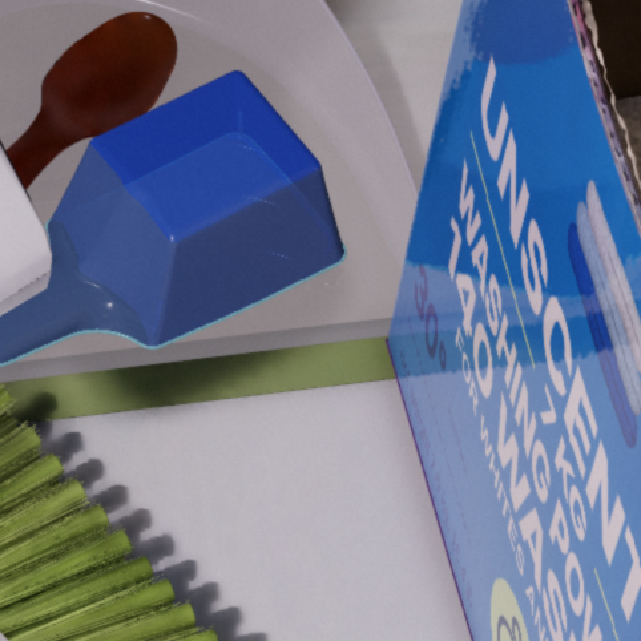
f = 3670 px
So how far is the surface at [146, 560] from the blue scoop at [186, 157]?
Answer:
0.137m
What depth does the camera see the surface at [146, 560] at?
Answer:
1.014m
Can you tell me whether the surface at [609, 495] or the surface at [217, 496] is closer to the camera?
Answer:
The surface at [609, 495]
